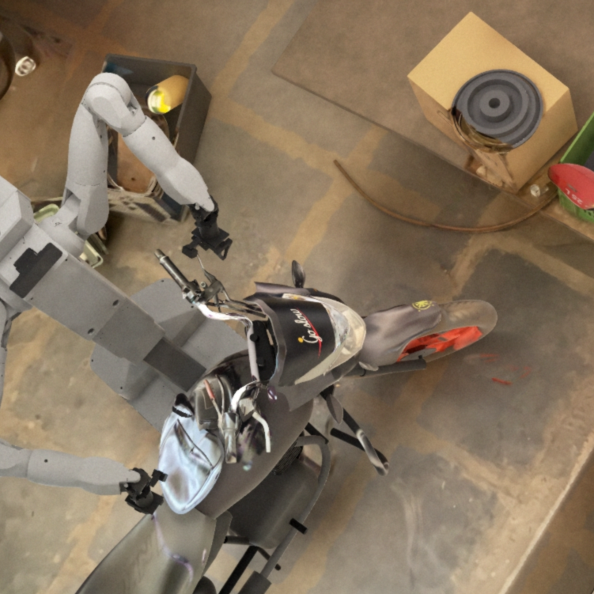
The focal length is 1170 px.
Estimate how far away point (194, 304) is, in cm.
371.2
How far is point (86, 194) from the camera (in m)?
3.461
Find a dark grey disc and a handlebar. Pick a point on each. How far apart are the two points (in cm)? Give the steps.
Dark grey disc: at (478, 122), depth ≈ 443.6 cm
Handlebar: at (247, 395), depth ≈ 362.0 cm
Difference in the image plane ≈ 127.1 cm
Depth difference = 443.6 - 362.0 = 81.6 cm
Distance = √(difference in the image plane² + depth difference²) = √(127.1² + 81.6²) = 151.0 cm
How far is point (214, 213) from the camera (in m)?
3.547
